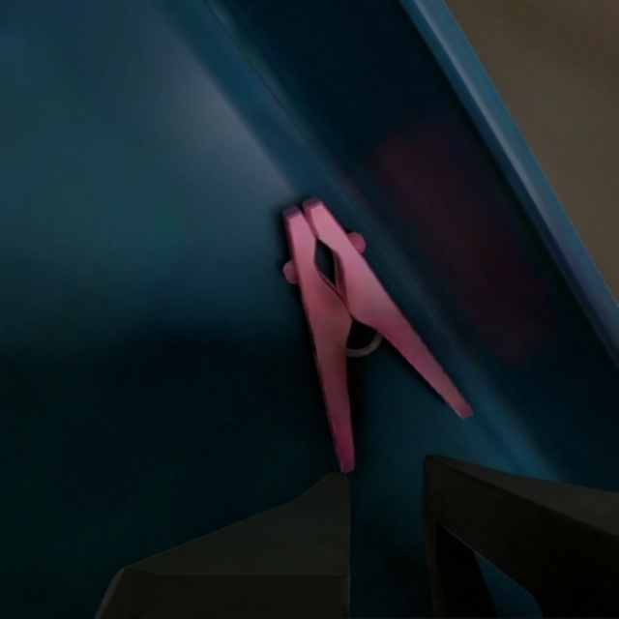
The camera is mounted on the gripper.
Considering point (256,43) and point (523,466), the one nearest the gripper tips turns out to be point (523,466).
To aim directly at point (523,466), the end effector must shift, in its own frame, down.
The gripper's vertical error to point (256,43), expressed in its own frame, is 0.079 m up.
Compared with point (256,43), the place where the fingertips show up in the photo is lower.
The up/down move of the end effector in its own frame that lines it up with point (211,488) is 0.013 m down.
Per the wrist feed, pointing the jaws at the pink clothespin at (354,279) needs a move up.
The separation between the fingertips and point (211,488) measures 0.046 m.
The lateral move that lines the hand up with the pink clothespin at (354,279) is 0.005 m to the left.
